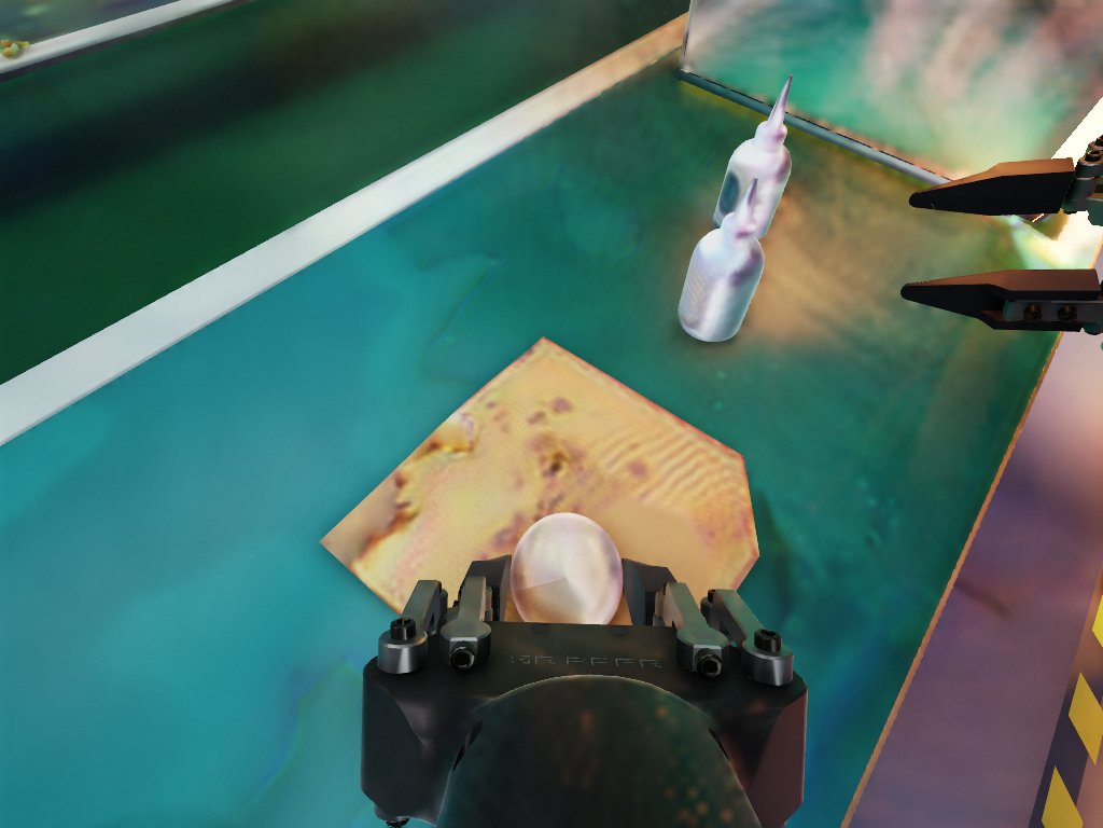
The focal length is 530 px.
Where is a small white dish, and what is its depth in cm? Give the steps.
Position in the image: (554, 567)
Edge pixels: (510, 568), (622, 568)
Apparent span = 622 - 510 = 112 px
True span: about 4.6 cm
Distance = focal length * true span / apparent span = 530 * 4.6 / 112 = 21.8 cm
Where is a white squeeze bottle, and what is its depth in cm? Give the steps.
Position in the image: (722, 290)
Edge pixels: (686, 277), (752, 295)
Apparent span = sqrt((752 - 686)^2 + (295 - 277)^2) = 68 px
True span: about 3.8 cm
Distance = focal length * true span / apparent span = 530 * 3.8 / 68 = 29.6 cm
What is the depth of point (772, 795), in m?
0.10
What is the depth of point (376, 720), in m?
0.10
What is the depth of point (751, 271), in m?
0.28
